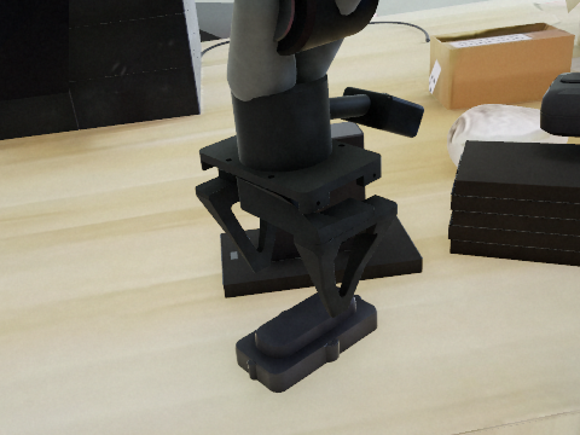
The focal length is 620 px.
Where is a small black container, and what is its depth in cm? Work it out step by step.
Location: (276, 347)
Endpoints: (290, 308), (323, 364)
Span in pixels = sqrt((323 - 290)**2 + (364 - 308)**2) = 65 px
Physical span ~ 4.6 cm
Depth = focal length * physical span / span in pixels = 620 * 4.6 / 65 = 43.9 cm
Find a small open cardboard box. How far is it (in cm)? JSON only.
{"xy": [497, 69], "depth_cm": 81.8}
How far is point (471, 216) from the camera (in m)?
0.508
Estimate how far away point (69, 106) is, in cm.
93.2
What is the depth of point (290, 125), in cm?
34.2
